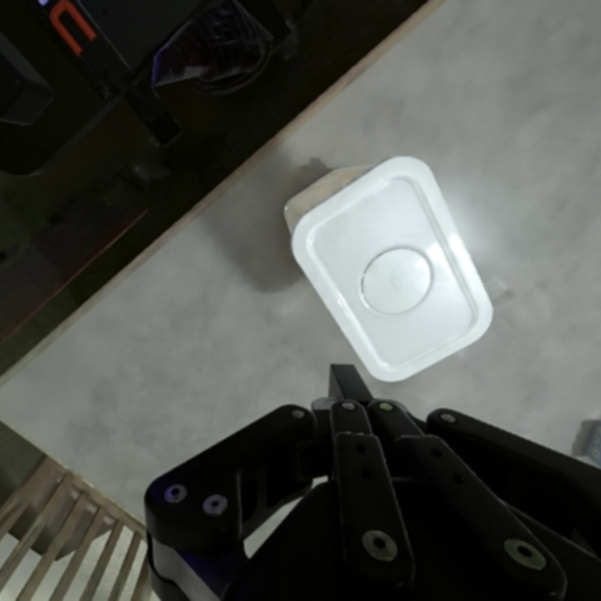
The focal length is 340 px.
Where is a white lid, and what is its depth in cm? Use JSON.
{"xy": [411, 318], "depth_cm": 26.6}
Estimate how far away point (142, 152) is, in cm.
105.4
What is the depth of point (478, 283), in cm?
25.5
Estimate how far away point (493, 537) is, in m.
0.065
